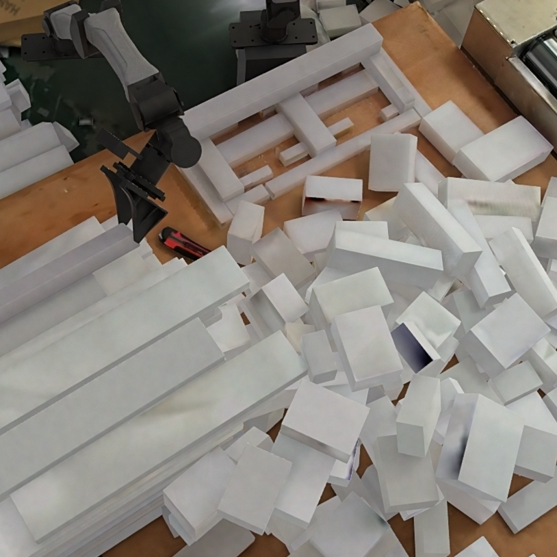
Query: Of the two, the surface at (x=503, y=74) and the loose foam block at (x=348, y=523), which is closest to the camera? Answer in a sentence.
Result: The loose foam block at (x=348, y=523) is in front.
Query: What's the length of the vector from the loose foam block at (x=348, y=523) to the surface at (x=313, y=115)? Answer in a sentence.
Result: It's about 2.9 ft.
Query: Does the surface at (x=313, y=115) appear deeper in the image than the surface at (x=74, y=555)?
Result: yes
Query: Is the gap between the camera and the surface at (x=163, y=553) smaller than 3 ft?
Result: no
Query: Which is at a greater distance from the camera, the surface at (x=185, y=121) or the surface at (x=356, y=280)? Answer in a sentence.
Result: It would be the surface at (x=185, y=121).
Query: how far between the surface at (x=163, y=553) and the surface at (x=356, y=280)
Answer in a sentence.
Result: It comes to 1.9 ft.
